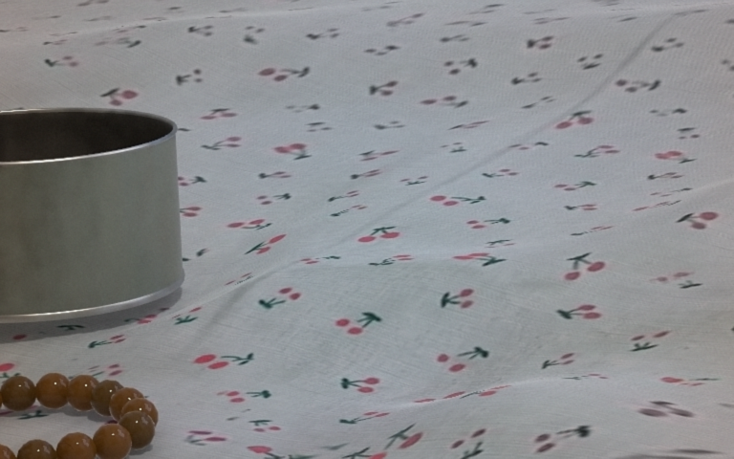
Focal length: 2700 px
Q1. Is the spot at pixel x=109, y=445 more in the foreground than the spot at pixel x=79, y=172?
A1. yes

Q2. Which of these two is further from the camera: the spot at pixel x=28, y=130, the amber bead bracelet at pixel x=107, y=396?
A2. Of the two, the spot at pixel x=28, y=130 and the amber bead bracelet at pixel x=107, y=396, the farther is the spot at pixel x=28, y=130.

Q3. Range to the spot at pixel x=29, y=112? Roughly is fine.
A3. The spot at pixel x=29, y=112 is at a depth of 94 cm.

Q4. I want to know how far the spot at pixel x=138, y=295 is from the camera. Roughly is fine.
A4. In camera coordinates, the spot at pixel x=138, y=295 has a depth of 87 cm.

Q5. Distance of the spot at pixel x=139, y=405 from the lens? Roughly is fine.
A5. The camera sees the spot at pixel x=139, y=405 at a depth of 75 cm.

